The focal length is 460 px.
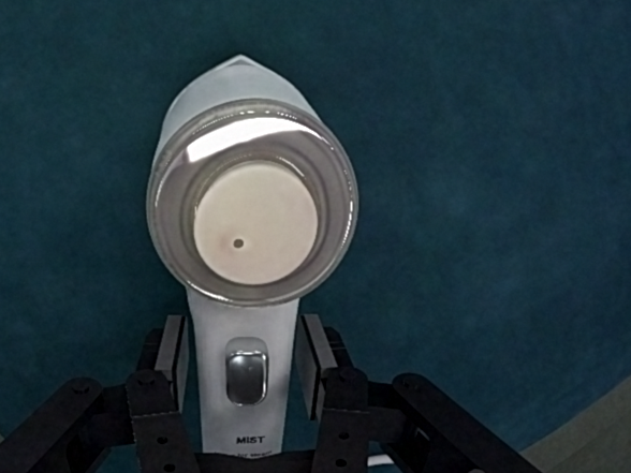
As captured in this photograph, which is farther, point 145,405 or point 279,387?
point 279,387

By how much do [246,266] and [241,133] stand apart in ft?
0.103

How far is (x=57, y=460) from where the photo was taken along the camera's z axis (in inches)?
3.57

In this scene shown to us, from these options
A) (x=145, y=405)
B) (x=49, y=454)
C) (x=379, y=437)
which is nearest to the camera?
(x=49, y=454)

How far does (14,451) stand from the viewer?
0.273 ft

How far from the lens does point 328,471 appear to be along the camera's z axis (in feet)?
0.296

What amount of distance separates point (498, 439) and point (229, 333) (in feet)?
0.276

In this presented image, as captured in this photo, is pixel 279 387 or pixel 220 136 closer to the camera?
pixel 220 136

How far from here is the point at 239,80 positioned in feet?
0.454

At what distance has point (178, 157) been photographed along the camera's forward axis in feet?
0.340

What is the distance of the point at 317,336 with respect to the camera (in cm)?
15.4

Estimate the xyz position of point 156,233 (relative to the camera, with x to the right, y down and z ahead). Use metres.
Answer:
(-0.040, 0.000, 0.110)

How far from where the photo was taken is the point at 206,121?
10.3 centimetres

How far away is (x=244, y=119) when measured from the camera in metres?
0.103

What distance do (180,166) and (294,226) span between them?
3.1 cm

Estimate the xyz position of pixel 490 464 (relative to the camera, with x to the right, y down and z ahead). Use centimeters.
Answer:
(4.4, 5.6, 9.7)

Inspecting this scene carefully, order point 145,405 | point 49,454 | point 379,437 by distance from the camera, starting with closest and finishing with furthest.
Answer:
point 49,454 → point 145,405 → point 379,437

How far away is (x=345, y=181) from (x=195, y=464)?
0.074 meters

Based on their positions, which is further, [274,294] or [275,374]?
[275,374]

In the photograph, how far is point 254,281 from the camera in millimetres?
108

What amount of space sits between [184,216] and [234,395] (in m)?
0.062

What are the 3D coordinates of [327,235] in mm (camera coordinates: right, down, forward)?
(3, 0, 116)

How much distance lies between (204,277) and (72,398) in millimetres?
50
